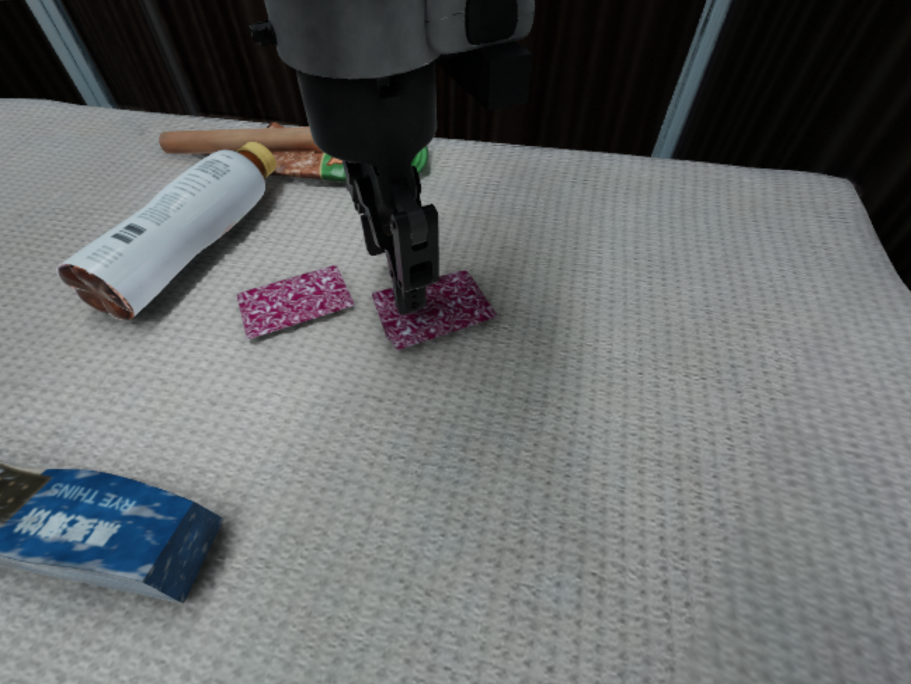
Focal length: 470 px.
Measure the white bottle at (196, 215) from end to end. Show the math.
Physical span ≈ 19.4 cm
Endpoints: (83, 301), (263, 165)
Span in the image = √((263 − 83)² + (301 − 165)²) = 226 px
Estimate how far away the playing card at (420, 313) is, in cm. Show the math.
Physical span ≈ 8.6 cm
Endpoints: (384, 326), (482, 293)
Span in the image = √((482 − 384)² + (326 − 293)²) = 103 px
Depth = focal length × physical span / span in the image = 470 × 8.6 / 103 = 39.2 cm
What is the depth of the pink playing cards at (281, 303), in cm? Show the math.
Physical span ≈ 8.6 cm
Endpoints: (241, 316), (345, 284)
Span in the image = √((345 − 241)² + (316 − 284)²) = 109 px
Depth = focal length × physical span / span in the image = 470 × 8.6 / 109 = 37.1 cm
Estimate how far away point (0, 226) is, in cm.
45.9
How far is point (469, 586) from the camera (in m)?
0.25
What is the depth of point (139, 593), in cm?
24.5
